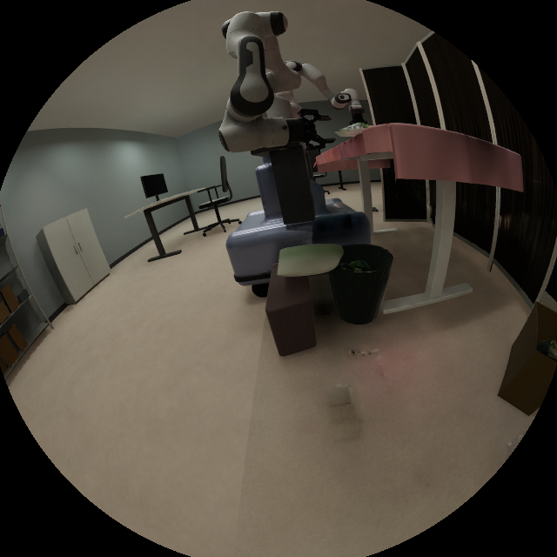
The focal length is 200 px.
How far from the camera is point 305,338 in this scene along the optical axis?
0.724 metres

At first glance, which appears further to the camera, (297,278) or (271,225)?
(271,225)

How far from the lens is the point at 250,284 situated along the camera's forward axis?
1040mm

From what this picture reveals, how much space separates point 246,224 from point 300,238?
401mm

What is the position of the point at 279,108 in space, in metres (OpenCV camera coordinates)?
(0.005, -0.698, 0.618)

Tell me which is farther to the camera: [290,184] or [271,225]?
[271,225]

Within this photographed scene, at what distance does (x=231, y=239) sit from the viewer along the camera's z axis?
930mm

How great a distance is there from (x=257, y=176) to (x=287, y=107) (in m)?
0.388

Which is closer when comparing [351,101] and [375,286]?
[375,286]

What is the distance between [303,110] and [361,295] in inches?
25.94

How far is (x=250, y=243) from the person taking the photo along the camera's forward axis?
92.1 cm

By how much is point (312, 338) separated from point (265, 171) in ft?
2.641

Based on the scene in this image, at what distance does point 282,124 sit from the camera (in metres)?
0.420

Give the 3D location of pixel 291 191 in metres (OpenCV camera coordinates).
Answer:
(0.057, -0.368, 0.790)

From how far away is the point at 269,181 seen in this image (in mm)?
931

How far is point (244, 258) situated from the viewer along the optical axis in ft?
3.156

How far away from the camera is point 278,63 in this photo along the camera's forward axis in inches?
18.18
